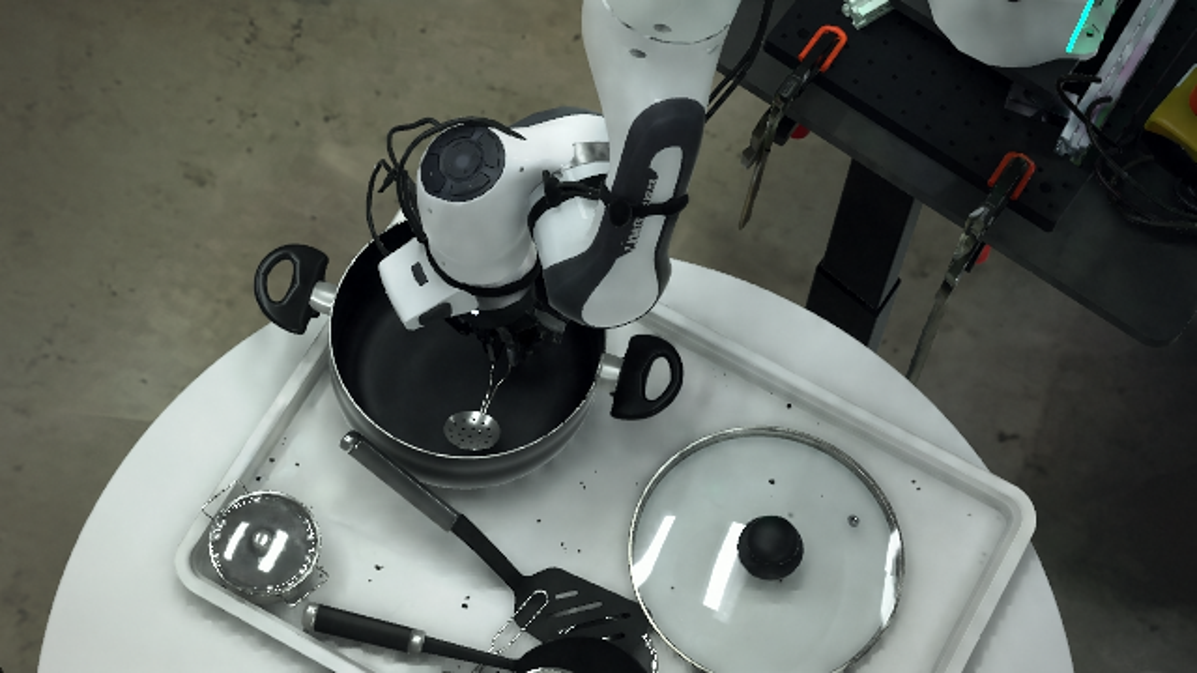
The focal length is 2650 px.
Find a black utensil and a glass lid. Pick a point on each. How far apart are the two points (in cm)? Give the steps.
Black utensil: pixel (580, 660), depth ~ 229.8 cm
Glass lid: pixel (810, 541), depth ~ 233.9 cm
Gap across the image ~ 22.6 cm
Depth gap = 233.9 - 229.8 = 4.1 cm
Total distance = sqrt(gap across the image**2 + depth gap**2) = sqrt(22.6**2 + 4.1**2) = 23.0 cm
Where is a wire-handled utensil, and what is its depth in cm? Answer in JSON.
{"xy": [481, 440], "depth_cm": 236.0}
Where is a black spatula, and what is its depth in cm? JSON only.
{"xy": [634, 630], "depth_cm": 231.9}
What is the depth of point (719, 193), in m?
3.316
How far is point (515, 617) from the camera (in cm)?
232.1
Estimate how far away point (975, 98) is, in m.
2.386
